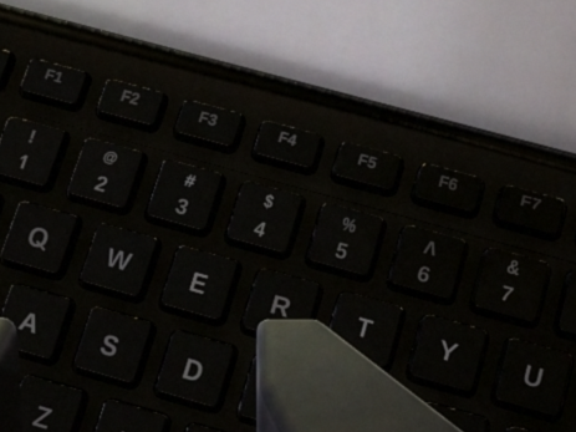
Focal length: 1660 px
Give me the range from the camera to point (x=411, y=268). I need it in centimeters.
~37.0 cm.
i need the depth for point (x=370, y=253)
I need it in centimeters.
~37.1 cm.
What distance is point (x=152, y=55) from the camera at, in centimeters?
~39.1 cm.
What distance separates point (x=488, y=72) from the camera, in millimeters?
~417 mm.
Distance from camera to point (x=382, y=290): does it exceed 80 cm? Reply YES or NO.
NO.
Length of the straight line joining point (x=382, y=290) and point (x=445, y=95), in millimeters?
~66 mm.
